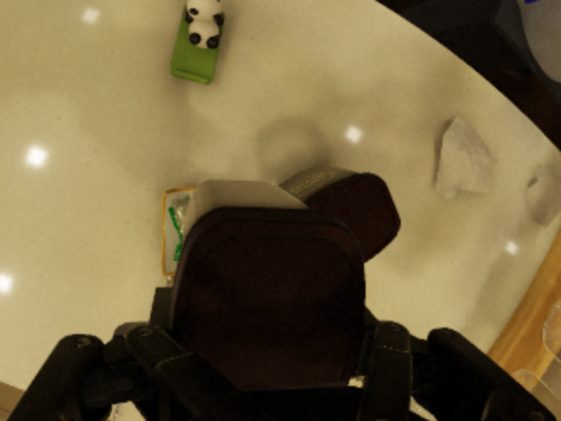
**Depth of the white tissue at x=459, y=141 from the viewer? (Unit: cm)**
It's 42.2 cm away.

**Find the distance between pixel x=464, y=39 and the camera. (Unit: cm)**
Its depth is about 59.1 cm.

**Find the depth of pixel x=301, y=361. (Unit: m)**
Somewhere near 0.133 m.

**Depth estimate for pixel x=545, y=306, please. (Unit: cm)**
Approximately 49.9 cm.

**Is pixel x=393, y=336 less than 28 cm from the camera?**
Yes.

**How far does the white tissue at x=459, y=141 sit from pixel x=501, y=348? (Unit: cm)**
Best guess: 31.6 cm.

